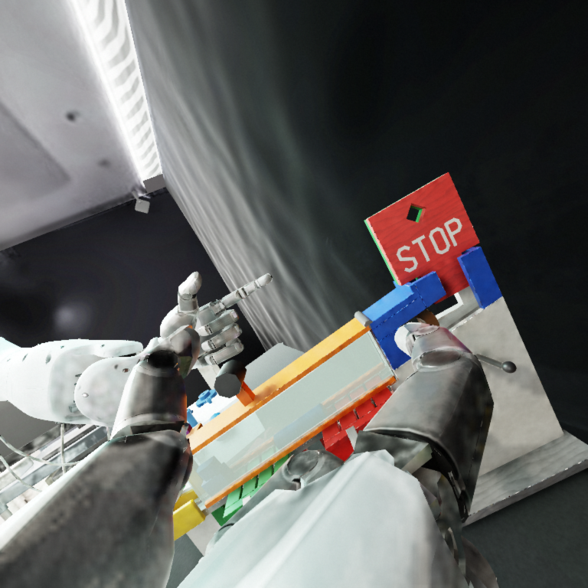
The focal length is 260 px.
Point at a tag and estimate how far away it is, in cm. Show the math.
Position in the image: (433, 239)
Endpoints: (405, 196), (455, 293)
Size in the image = sqrt((455 - 405)^2 + (293 - 196)^2) = 109 px
Real size ≈ 8.1 cm
Depth = focal length * real size / size in the image = 260 * 8.1 / 109 = 19.3 cm
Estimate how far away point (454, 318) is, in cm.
21.1
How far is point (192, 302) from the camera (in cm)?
31.9
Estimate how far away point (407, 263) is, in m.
0.19
